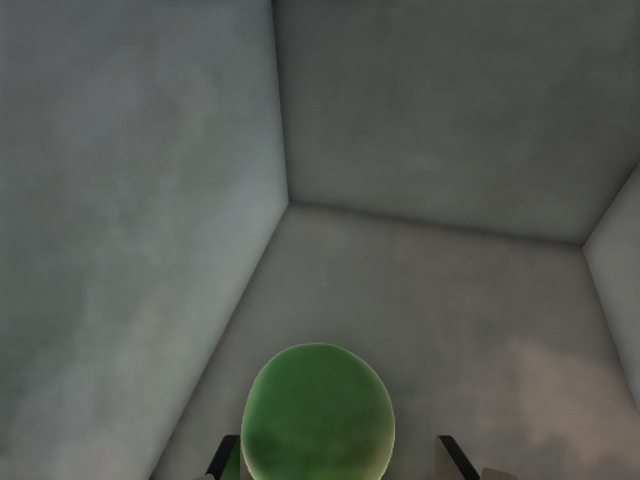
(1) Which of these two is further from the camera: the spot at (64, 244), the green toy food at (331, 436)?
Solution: the green toy food at (331, 436)
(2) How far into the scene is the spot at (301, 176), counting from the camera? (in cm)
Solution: 32 cm
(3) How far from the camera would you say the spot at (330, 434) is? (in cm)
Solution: 15 cm
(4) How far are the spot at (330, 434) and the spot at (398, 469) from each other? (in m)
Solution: 0.06 m
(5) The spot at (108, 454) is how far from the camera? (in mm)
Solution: 150 mm
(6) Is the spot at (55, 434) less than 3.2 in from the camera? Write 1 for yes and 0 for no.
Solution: 0
